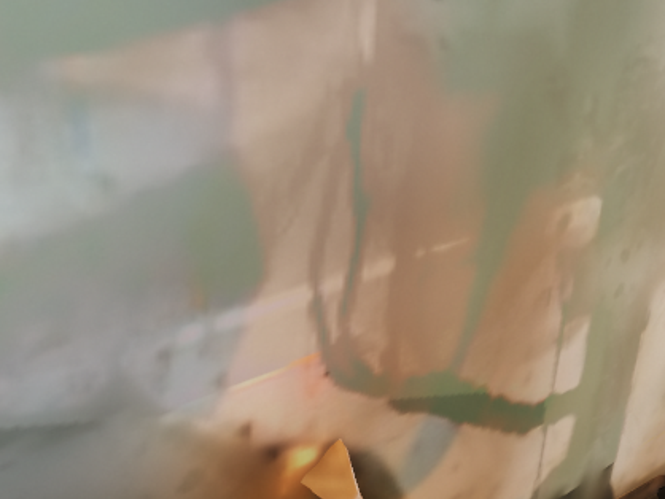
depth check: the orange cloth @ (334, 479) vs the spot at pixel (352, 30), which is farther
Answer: the orange cloth @ (334, 479)
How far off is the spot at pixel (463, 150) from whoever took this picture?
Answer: 0.478 meters
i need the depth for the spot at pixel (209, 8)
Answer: 0.333 meters
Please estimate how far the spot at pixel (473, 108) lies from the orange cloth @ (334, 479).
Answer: 0.260 meters
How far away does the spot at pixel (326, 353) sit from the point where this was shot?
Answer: 0.463 meters
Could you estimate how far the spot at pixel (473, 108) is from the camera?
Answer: 0.471 meters
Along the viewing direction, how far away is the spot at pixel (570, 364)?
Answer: 0.663 meters
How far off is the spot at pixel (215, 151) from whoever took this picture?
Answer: 0.362 meters
